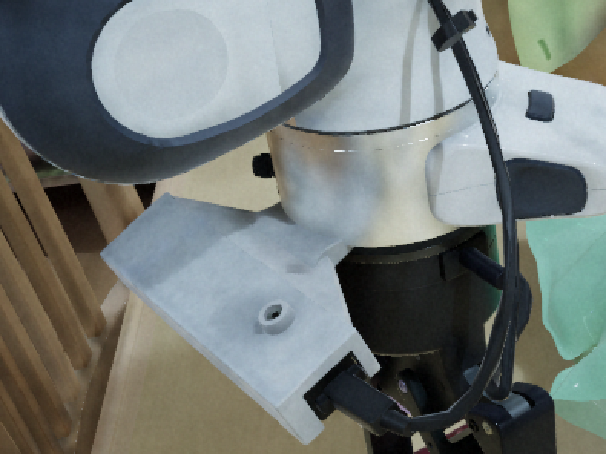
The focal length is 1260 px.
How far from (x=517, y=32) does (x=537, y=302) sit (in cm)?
16.2

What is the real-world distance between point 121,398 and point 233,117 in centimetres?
39.6

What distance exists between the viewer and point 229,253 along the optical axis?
0.455 meters

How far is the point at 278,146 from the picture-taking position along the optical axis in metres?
0.452

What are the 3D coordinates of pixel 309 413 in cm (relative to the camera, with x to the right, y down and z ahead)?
(0.2, 5.9, 40.1)

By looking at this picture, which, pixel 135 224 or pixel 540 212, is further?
pixel 135 224

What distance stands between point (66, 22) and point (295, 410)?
0.136 metres

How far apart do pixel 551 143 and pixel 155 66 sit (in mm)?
146

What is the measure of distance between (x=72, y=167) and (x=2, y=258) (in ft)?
2.115

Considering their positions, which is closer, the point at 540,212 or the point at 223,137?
the point at 223,137

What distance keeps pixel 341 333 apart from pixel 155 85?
97mm

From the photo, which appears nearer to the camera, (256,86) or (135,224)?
(256,86)

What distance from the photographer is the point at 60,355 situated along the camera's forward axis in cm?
107.2

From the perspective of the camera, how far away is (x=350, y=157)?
1.415ft

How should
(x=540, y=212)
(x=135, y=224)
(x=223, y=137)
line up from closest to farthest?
(x=223, y=137) < (x=540, y=212) < (x=135, y=224)

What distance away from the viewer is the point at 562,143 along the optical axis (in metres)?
0.435

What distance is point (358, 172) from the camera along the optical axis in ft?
1.423

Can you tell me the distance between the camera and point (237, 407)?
71.9 centimetres

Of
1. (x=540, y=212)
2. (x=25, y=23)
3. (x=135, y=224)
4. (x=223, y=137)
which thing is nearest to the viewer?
(x=25, y=23)

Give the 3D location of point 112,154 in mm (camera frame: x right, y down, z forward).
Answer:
(-56, -21, 377)

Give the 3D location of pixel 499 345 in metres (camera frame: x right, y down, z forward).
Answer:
(0.056, 0.034, 0.357)

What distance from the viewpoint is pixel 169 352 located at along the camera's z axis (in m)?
0.773

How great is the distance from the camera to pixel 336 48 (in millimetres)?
390
